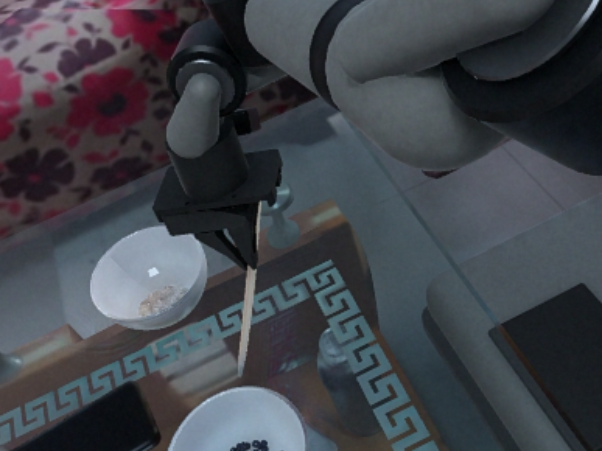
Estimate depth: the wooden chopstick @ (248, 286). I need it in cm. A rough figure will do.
62cm.
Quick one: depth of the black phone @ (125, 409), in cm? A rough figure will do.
66cm.
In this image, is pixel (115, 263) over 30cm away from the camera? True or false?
True.
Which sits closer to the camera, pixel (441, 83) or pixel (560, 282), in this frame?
Pixel (441, 83).
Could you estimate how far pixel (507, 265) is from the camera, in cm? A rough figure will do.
97cm.
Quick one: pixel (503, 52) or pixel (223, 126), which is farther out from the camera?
Pixel (223, 126).
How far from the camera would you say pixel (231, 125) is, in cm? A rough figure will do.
55cm.
